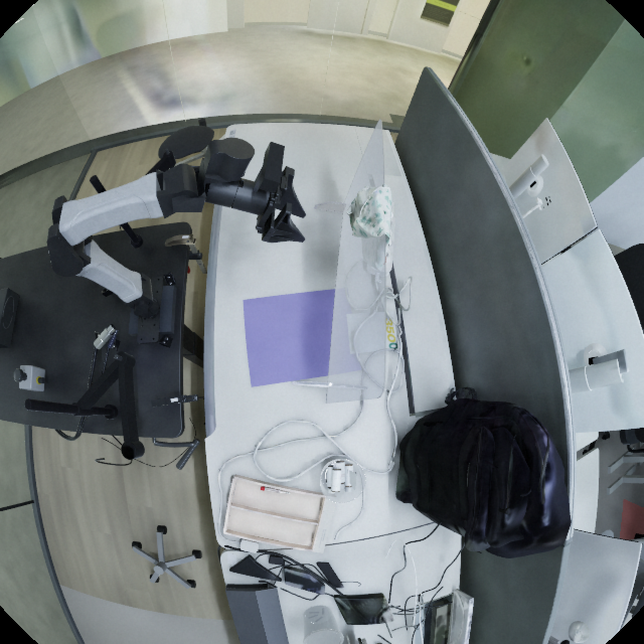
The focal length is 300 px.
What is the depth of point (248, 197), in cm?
45.3
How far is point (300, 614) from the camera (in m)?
0.58
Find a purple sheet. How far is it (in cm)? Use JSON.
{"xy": [291, 331], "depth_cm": 84.7}
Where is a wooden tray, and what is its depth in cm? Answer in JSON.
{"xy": [249, 508], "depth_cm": 67.0}
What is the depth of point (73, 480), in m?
1.14
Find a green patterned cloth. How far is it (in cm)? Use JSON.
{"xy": [372, 212], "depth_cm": 53.8}
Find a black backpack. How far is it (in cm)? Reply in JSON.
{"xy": [517, 514], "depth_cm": 37.3}
